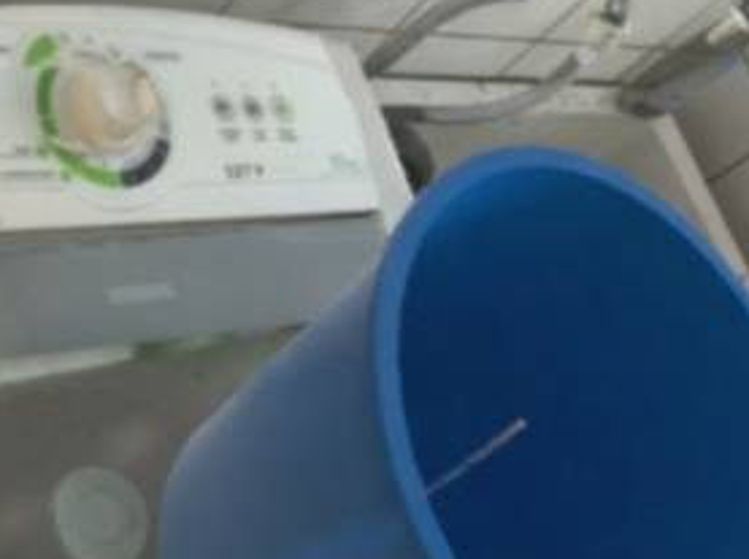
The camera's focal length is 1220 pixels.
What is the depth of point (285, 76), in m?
0.91
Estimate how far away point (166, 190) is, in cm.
82.4
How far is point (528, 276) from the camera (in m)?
0.69
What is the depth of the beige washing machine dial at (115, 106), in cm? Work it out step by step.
Actual size ≈ 5.9 cm
Edges: (70, 124), (156, 92)
Apparent size = sqrt((156 - 70)^2 + (124 - 92)^2) = 92 px
Depth = focal length * actual size / apparent size = 1220 * 5.9 / 92 = 78.2 cm
